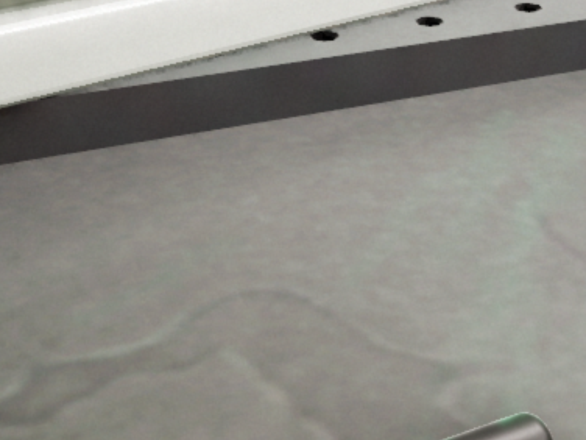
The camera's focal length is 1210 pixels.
Operator: In this picture, how far from the camera is the spot at x=112, y=295, in cm? Leave out the unit.
Robot: 20.0
Operator: camera to the spot at x=376, y=212 distance pls
(in cm) Leave out the unit.
Robot: 22.1
Operator: How far is the spot at x=162, y=381 from me, looking through this camera, in cm? Leave out the unit.
Robot: 17.8
